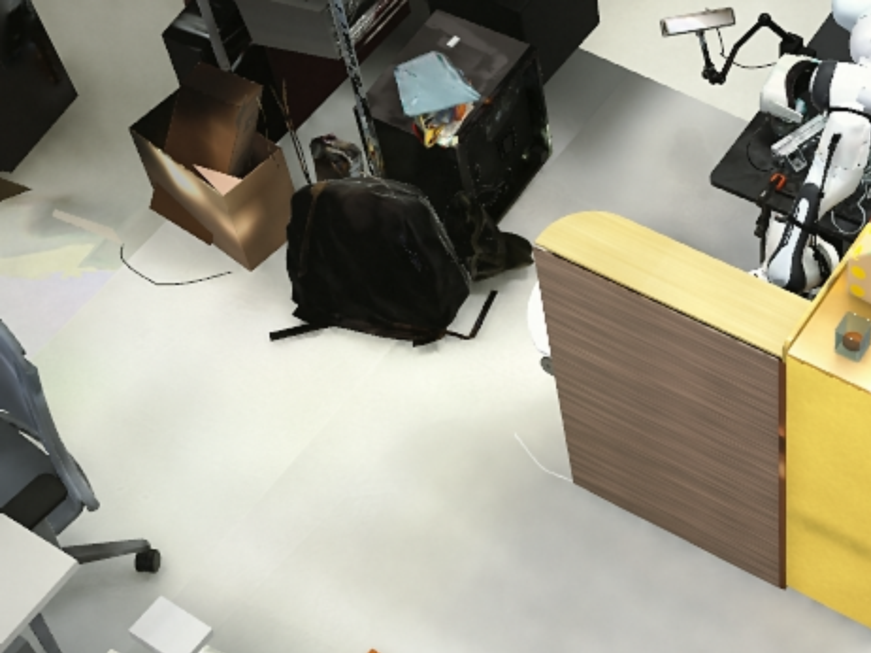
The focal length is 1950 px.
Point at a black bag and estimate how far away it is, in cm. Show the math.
Location: (383, 268)
Opposite edges: (382, 337), (388, 179)
Size in pixels = sqrt((388 - 382)^2 + (337 - 179)^2) = 158 px
Real size: about 44.0 cm
Depth = focal length * real size / size in pixels = 1950 * 44.0 / 158 = 543.0 cm
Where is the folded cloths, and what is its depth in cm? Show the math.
Location: (427, 89)
Opposite edges: (415, 58), (457, 131)
Size in pixels = sqrt((457 - 415)^2 + (131 - 58)^2) = 84 px
Real size: about 22.7 cm
Depth = focal length * real size / size in pixels = 1950 * 22.7 / 84 = 527.0 cm
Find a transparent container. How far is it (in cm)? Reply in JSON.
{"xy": [866, 327], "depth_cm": 396.2}
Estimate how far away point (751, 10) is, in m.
5.983
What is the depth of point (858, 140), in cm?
410.7
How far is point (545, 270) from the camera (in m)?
4.295
